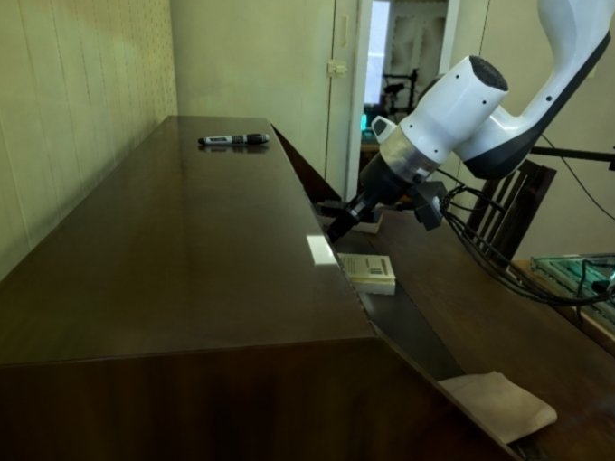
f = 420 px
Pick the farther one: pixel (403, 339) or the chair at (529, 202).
chair at (529, 202)
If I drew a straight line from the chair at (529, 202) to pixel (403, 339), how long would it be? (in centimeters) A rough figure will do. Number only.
86
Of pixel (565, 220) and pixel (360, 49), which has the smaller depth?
pixel (360, 49)
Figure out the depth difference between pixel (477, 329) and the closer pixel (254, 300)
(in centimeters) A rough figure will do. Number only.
43
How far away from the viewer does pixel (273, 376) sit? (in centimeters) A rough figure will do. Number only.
27
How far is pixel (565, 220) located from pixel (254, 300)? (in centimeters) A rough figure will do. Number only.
216
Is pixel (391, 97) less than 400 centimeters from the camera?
Yep
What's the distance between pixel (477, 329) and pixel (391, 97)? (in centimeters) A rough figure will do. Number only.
113
